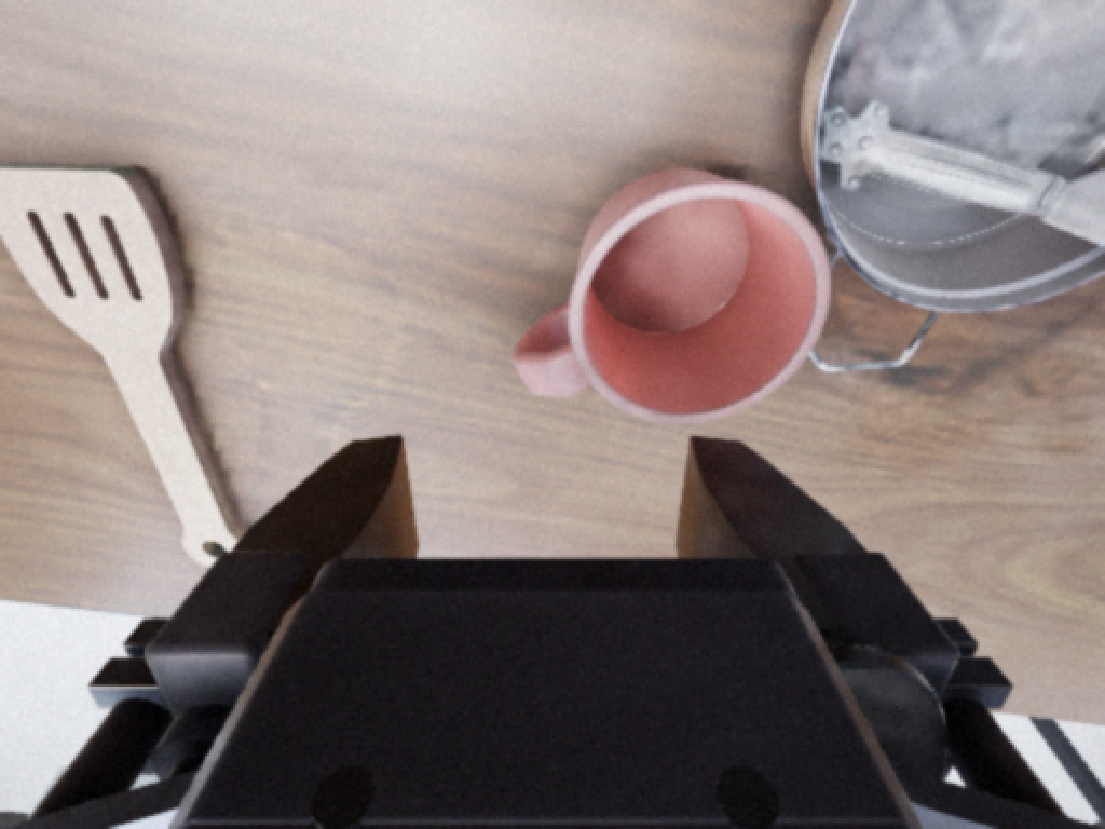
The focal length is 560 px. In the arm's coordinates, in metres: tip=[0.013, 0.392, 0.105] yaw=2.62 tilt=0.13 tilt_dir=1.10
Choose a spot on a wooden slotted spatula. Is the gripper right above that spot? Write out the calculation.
Wooden slotted spatula: at (128, 255)
Where the gripper would land: (551, 374)
Gap right in the picture ~ -0.117 m
Gap up in the picture ~ 0.018 m
Picture right, in the arm's axes = (cos(yaw), sin(yaw)) = (cos(2.62), sin(2.62)) = (-0.867, 0.498)
Picture up, in the arm's axes = (-sin(yaw), cos(yaw)) = (-0.498, -0.867)
Move = gap right * picture right + gap up * picture up = -0.117 * (-0.867, 0.498) + 0.018 * (-0.498, -0.867) = (0.092, -0.074) m
New position = tip + move = (0.013, 0.392) + (0.092, -0.074) = (0.105, 0.318) m
Length of the move = sqrt(0.092**2 + (-0.074)**2) = 0.118 m
Lined up (within 0.02 m)? 0.118 >= 0.02, so no
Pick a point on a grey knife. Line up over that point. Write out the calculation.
Grey knife: at (864, 156)
Where the gripper would land: (551, 374)
Gap right in the picture ~ 0.077 m
Gap up in the picture ~ 0.045 m
Picture right, in the arm's axes = (cos(yaw), sin(yaw)) = (cos(2.62), sin(2.62)) = (-0.867, 0.498)
Picture up, in the arm's axes = (-sin(yaw), cos(yaw)) = (-0.498, -0.867)
Move = gap right * picture right + gap up * picture up = 0.077 * (-0.867, 0.498) + 0.045 * (-0.498, -0.867) = (-0.089, -0.001) m
New position = tip + move = (0.013, 0.392) + (-0.089, -0.001) = (-0.076, 0.391) m
Length of the move = sqrt((-0.089)**2 + (-0.001)**2) = 0.089 m
Lined up before the move (within 0.02 m)? 0.089 >= 0.02, so no
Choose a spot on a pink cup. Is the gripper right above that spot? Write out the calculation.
Pink cup: at (752, 299)
Where the gripper would land: (551, 374)
Gap right in the picture ~ 0.056 m
Gap up in the picture ~ 0.008 m
Picture right, in the arm's axes = (cos(yaw), sin(yaw)) = (cos(2.62), sin(2.62)) = (-0.867, 0.498)
Picture up, in the arm's axes = (-sin(yaw), cos(yaw)) = (-0.498, -0.867)
Move = gap right * picture right + gap up * picture up = 0.056 * (-0.867, 0.498) + 0.008 * (-0.498, -0.867) = (-0.053, 0.021) m
New position = tip + move = (0.013, 0.392) + (-0.053, 0.021) = (-0.040, 0.413) m
Length of the move = sqrt((-0.053)**2 + 0.021**2) = 0.057 m
Lined up (within 0.02 m)? 0.057 >= 0.02, so no
